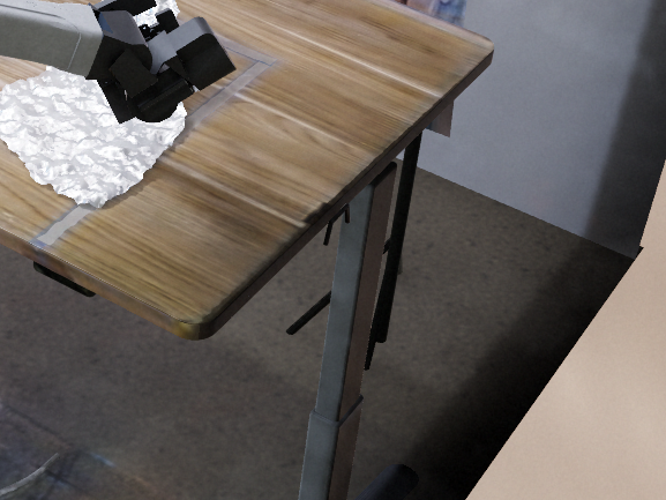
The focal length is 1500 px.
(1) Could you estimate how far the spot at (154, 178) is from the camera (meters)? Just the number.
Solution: 1.77
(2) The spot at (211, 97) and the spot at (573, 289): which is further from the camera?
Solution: spot at (573, 289)
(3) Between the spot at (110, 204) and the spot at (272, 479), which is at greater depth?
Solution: spot at (272, 479)
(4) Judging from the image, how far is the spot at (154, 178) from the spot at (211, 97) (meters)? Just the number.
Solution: 0.19
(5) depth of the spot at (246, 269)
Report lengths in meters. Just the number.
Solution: 1.66
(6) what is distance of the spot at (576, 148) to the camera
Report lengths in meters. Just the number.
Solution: 3.03
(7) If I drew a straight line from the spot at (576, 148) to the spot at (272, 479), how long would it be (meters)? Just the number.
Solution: 0.97
